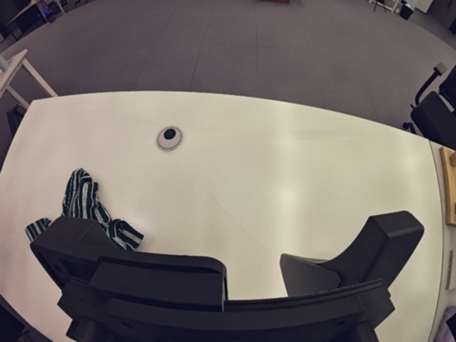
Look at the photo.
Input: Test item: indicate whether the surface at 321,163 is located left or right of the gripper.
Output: right
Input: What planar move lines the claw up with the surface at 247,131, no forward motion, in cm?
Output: 2.9 cm to the right and 2.7 cm up
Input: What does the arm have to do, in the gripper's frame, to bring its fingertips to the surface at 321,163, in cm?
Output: 17.9 cm to the right, 2.0 cm down and 25.1 cm forward
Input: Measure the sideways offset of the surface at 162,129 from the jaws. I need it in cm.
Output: 15.1 cm to the left
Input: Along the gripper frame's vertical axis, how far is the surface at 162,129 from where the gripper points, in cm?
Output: 3.3 cm up
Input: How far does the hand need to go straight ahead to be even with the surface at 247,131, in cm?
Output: 30.2 cm
